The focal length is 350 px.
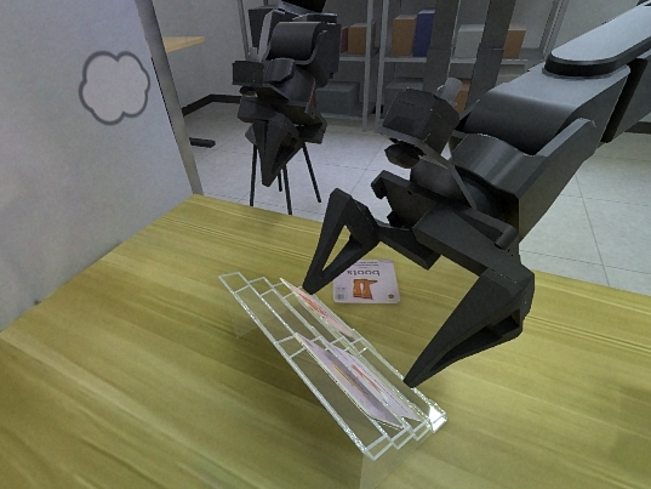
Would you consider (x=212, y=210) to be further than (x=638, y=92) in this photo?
Yes

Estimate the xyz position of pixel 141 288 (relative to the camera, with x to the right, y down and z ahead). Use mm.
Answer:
(-243, 58, 447)

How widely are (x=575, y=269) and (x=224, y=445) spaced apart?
1.701 meters

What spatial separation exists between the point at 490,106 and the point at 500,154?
0.049 meters

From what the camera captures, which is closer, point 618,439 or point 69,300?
point 618,439

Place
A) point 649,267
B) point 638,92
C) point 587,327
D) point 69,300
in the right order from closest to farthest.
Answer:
point 638,92 < point 587,327 < point 69,300 < point 649,267

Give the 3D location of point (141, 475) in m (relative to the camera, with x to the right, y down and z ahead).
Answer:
(-0.151, 0.188, 0.272)

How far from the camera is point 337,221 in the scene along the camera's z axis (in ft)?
0.845

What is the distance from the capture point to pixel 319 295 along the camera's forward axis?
433mm

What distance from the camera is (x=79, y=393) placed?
0.329 m

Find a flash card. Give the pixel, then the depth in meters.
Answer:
(363, 401), 0.222 meters

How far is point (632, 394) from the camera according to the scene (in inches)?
12.99

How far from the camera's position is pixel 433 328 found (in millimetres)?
391

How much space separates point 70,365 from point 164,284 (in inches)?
5.37

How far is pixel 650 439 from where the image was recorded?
29.9 cm

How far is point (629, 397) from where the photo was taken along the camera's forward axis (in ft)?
1.076

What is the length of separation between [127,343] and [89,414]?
0.080 m

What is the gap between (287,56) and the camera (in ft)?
1.474
